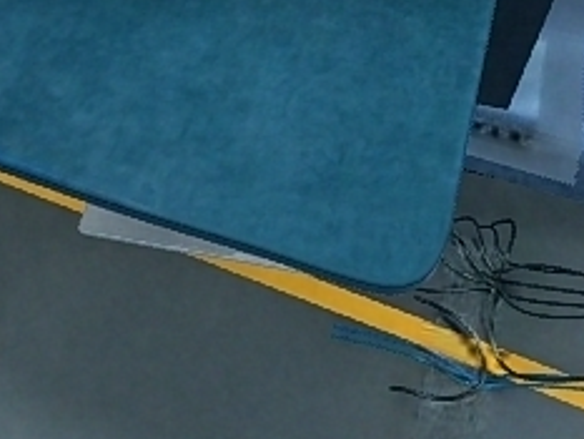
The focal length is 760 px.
Tell me how far into the scene the spot at x=96, y=134 sits, measured from the camera. Roughly is fine. Tell me briefly. Answer: Its depth is about 64 centimetres.
Depth to the spot at x=216, y=239, please. Roughly is fine. Tell me briefly. Answer: Looks like 62 centimetres.
Report the depth value at the spot at x=347, y=84. Roughly is fine. Tell me briefly. Answer: 65 centimetres.
does the spot at x=166, y=141 exceed 40 centimetres in distance from the camera Answer: Yes.
How far away does the spot at x=317, y=159 sit from the point where this was shot? Roughly is fine. Tell me briefly. Answer: 63 centimetres.
depth of the spot at x=206, y=124
Roughly is fine. Tell me briefly. Answer: The depth is 64 centimetres.
If you measured straight from the spot at x=166, y=141 to the spot at x=206, y=124 with a ruler, what would you get? Roughly is fine. Tell me briefly. Answer: My estimate is 4 centimetres.
